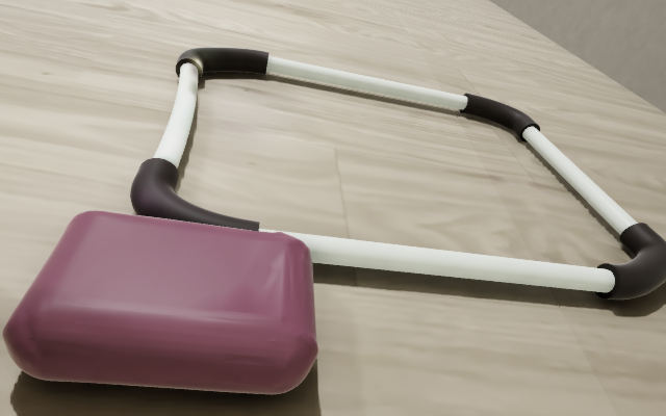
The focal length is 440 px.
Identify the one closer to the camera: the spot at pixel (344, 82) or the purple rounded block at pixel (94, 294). the purple rounded block at pixel (94, 294)
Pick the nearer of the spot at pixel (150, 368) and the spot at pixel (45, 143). the spot at pixel (150, 368)
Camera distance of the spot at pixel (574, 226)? about 34.8 centimeters
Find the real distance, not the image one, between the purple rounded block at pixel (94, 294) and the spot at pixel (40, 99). about 22.8 centimeters
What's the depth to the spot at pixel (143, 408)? about 16.1 centimeters
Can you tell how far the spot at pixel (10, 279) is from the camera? about 19.1 centimeters
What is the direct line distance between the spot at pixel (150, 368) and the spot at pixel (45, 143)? about 19.4 centimeters
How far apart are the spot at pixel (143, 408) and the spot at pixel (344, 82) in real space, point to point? about 36.5 centimeters
